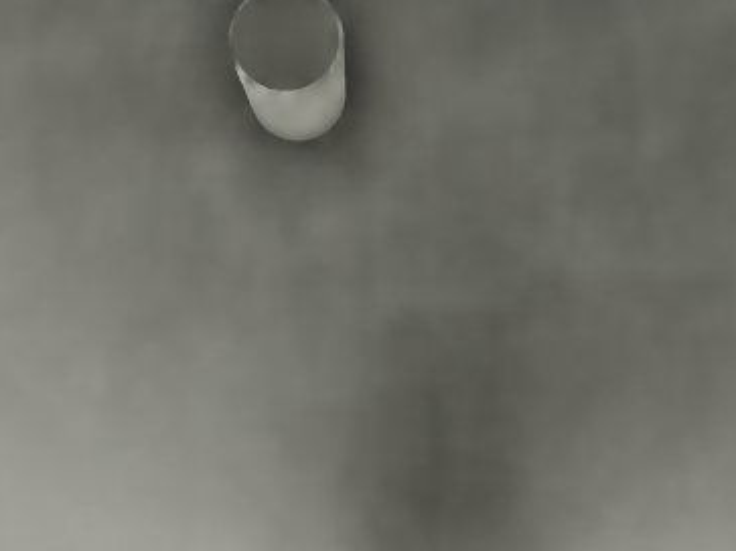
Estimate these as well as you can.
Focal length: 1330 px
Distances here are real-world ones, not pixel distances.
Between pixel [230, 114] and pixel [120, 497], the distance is 3.1 cm.
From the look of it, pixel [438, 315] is 10.4 cm from the camera.
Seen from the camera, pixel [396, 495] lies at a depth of 10.4 cm.
